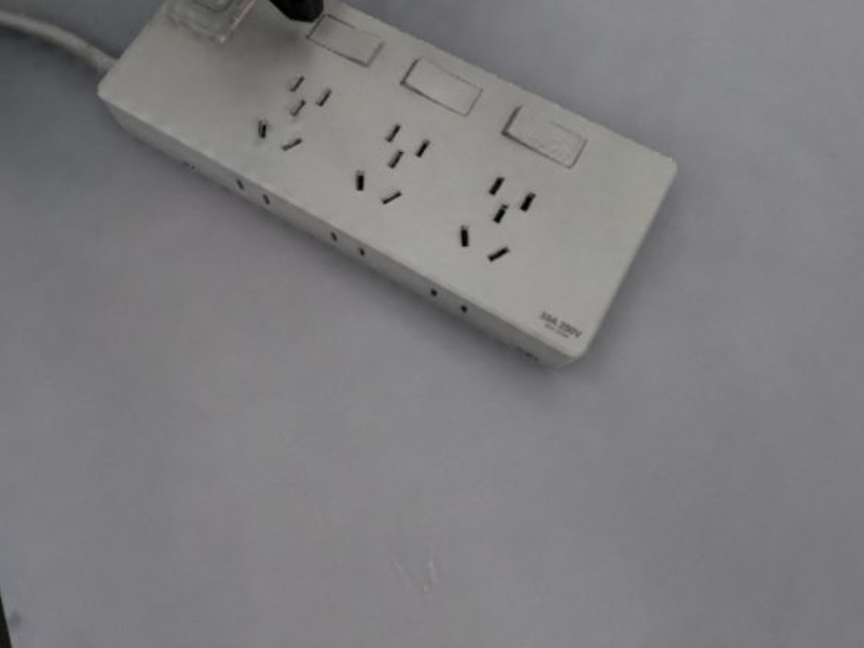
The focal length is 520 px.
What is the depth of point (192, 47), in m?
0.213
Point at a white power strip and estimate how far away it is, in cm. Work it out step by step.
Position in the image: (434, 158)
Endpoints: (142, 29), (627, 271)
Span in the image = √((627 − 142)² + (271 − 29)²) = 542 px
True span ≈ 21.2 cm
Distance from the camera = focal length × true span / span in the image = 520 × 21.2 / 542 = 20.3 cm
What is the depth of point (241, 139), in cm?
20.2
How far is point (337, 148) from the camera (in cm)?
20.0
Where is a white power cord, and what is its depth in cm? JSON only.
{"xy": [92, 53], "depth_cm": 22.4}
